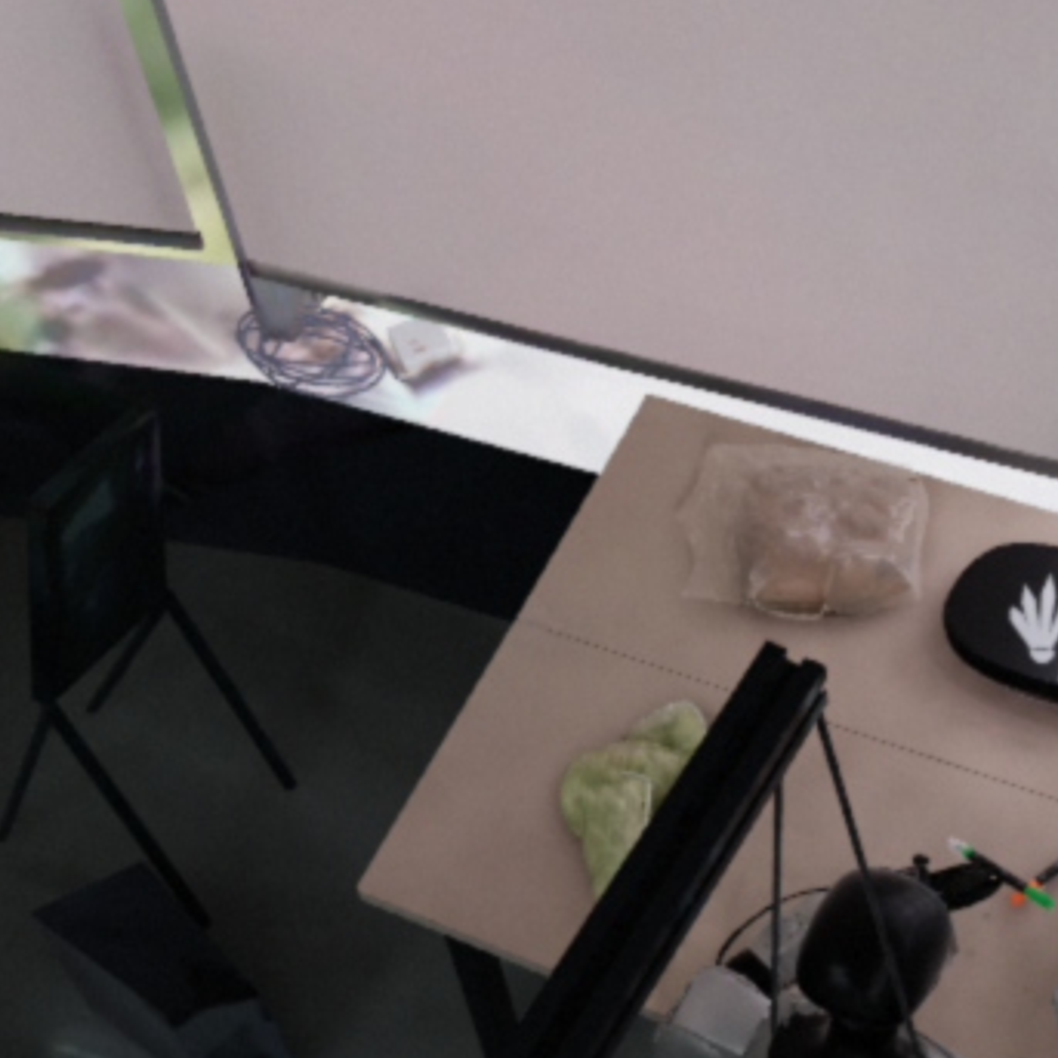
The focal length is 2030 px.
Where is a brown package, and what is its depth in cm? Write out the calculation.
Pixel: (871, 535)
Edge pixels: (678, 522), (921, 542)
Span in the image = sqrt((921 - 678)^2 + (542 - 522)^2) = 244 px
Actual span ≈ 30.6 cm
Distance from the camera = focal length * actual span / span in the image = 2030 * 30.6 / 244 = 254.6 cm
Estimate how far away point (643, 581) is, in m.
2.543
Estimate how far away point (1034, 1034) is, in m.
2.082
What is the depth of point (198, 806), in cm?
329.9
